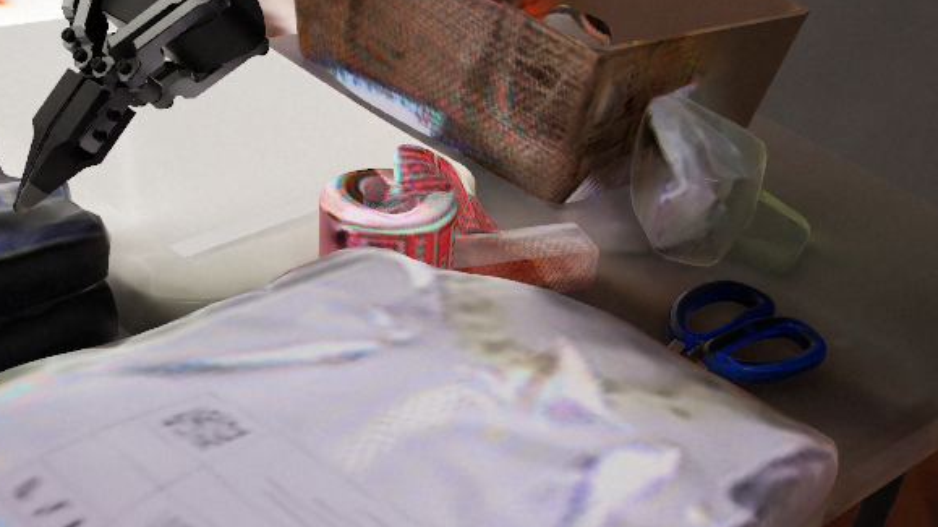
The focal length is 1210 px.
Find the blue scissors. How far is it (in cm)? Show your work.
Location: (768, 372)
Endpoints: (674, 300), (815, 371)
Span in the image = sqrt((815 - 674)^2 + (371 - 300)^2) = 158 px
Real span: about 9.2 cm
Distance = focal length * real span / span in the image = 1210 * 9.2 / 158 = 70.5 cm
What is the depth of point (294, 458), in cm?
41.6
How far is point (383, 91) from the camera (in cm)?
85.4
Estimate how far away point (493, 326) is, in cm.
50.2
